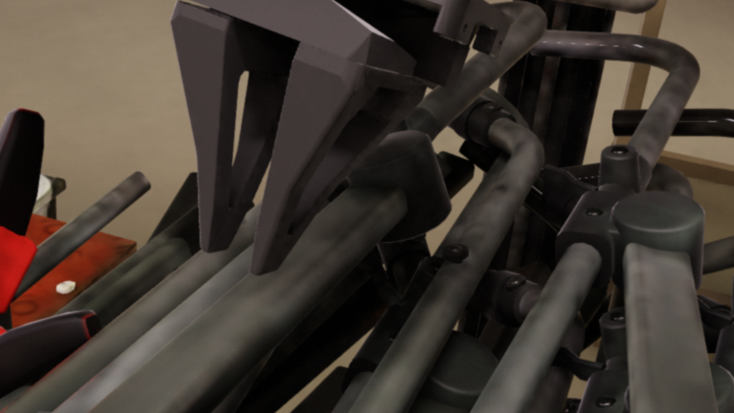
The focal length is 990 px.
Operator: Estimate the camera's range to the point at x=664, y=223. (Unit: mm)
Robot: Approx. 422mm.
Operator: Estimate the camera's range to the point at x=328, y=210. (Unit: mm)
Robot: Approx. 400mm.
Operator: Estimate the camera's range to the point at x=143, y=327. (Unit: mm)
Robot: Approx. 378mm.
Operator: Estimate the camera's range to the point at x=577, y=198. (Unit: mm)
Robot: Approx. 492mm.
